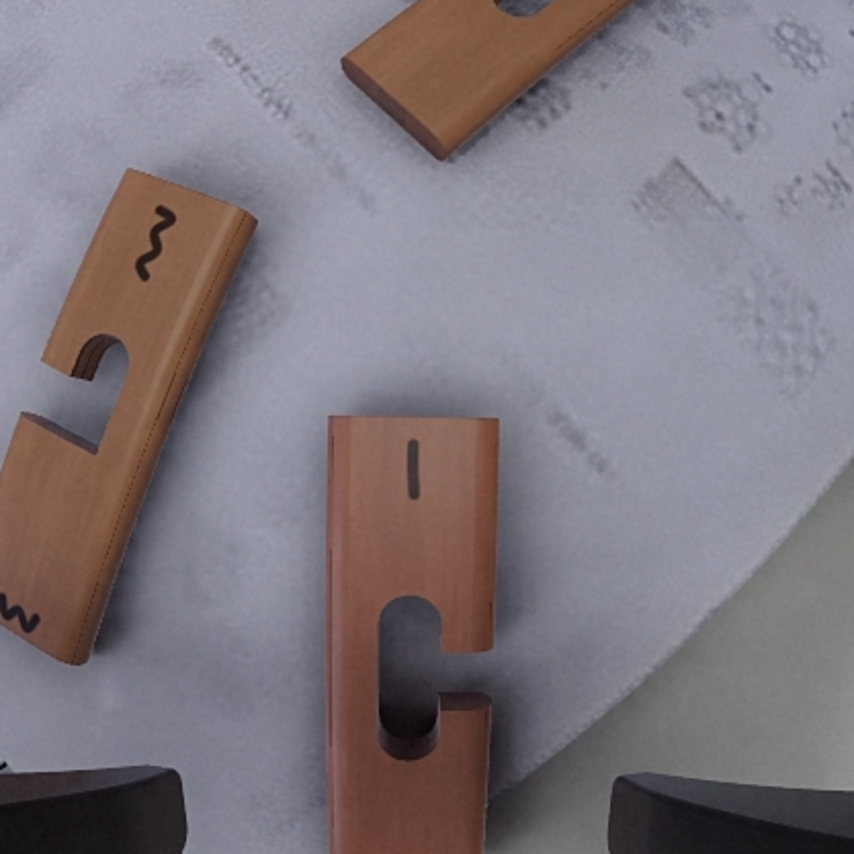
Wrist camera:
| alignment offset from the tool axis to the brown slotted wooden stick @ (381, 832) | 0 centimetres to the left, 3 centimetres down |
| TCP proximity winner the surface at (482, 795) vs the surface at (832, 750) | the surface at (482, 795) |
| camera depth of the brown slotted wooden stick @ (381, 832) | 10 centimetres |
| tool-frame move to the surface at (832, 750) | 9 centimetres to the right, 3 centimetres down, 5 centimetres forward |
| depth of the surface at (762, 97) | 13 centimetres |
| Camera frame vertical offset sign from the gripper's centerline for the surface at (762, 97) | up |
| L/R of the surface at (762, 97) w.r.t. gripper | right |
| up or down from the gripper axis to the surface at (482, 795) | down |
